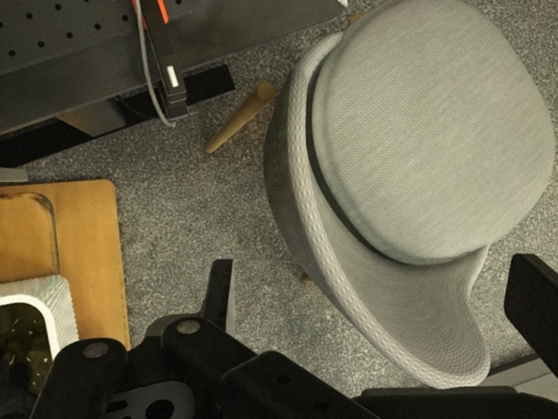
Would you say the grey chair at [395, 119] is behind the white basket at [60, 315], depth-wise, from the camera's view? Answer yes or no.
Yes
Please give distance of the grey chair at [395, 119] from the white basket at [60, 315].
56.7 centimetres
Which one is farther, camera-wise: pixel [46, 324] or pixel [494, 361]?
Pixel [494, 361] is deeper.
